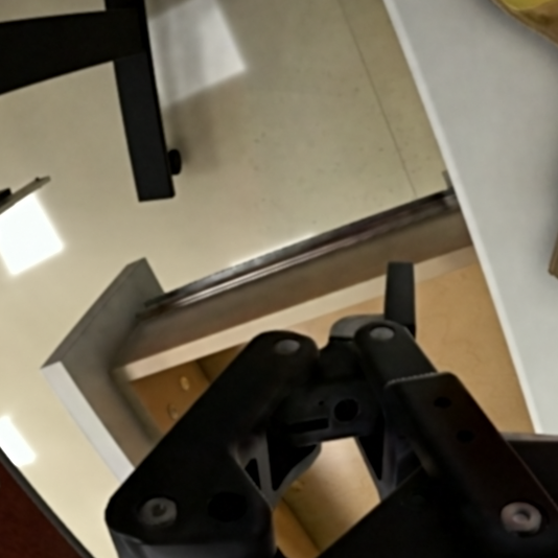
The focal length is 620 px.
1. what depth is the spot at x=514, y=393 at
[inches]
~18.1 inches.
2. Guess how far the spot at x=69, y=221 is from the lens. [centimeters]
~124.5 centimeters.
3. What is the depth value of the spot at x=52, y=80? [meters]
~1.124 meters.
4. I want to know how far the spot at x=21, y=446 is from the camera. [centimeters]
~155.6 centimeters.
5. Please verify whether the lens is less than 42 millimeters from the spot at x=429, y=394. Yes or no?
No.
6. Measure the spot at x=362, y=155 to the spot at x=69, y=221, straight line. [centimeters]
~61.0 centimeters.
